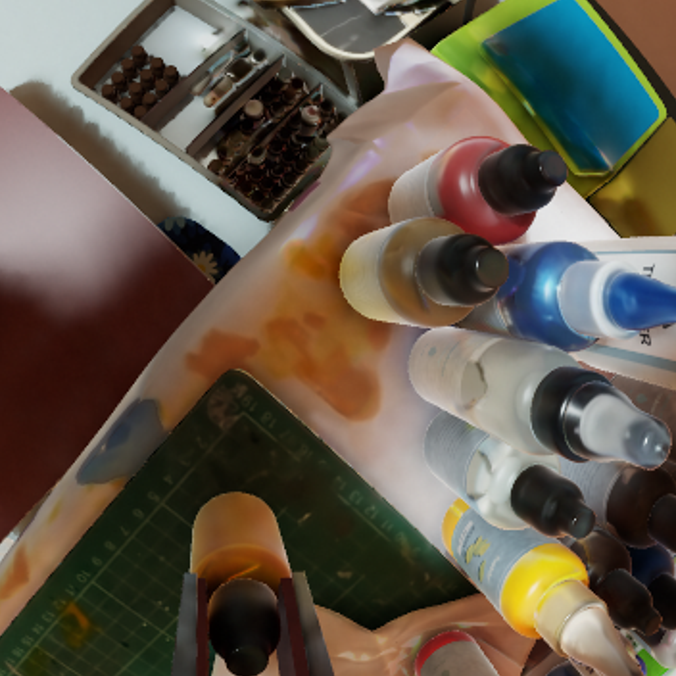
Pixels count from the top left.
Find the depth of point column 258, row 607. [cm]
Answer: Approximately 11.6cm
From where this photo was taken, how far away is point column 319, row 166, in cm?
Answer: Approximately 83.2cm
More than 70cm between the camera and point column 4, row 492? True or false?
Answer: False
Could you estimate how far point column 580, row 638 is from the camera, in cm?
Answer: Approximately 13.5cm
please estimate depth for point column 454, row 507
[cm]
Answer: Approximately 22.1cm
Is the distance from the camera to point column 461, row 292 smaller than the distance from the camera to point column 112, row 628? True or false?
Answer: True
